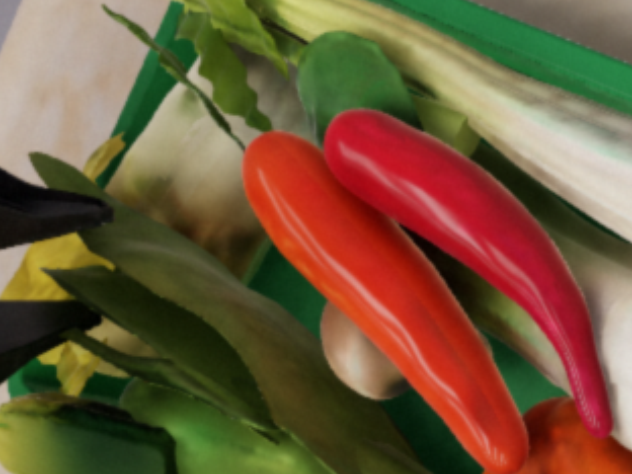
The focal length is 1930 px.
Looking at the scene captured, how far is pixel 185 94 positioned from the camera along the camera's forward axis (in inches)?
32.20

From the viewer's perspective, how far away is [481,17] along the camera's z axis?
724 millimetres

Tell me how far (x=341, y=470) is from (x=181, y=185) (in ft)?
0.517

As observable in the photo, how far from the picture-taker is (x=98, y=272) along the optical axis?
0.801m

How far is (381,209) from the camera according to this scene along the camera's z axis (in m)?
0.696

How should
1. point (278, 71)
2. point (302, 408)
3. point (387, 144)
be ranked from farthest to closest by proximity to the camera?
point (278, 71)
point (302, 408)
point (387, 144)

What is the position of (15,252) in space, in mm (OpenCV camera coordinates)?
(-162, 8, 1031)

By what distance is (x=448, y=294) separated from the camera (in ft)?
2.253

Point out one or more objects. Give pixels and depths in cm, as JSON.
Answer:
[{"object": "red chili pepper", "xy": [400, 179], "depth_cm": 67.9}, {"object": "green vegetable", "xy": [242, 369], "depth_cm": 77.2}]

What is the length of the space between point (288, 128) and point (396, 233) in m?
0.116

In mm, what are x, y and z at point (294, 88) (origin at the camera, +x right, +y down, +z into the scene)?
(-9, -62, 797)

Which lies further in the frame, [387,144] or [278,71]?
[278,71]

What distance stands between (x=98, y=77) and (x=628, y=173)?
1.413 feet

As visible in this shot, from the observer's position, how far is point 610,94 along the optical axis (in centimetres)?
67.3

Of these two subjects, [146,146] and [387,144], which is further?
[146,146]

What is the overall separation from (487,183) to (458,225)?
0.063ft

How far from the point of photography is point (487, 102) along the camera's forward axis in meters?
0.703

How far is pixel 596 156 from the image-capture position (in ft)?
2.167
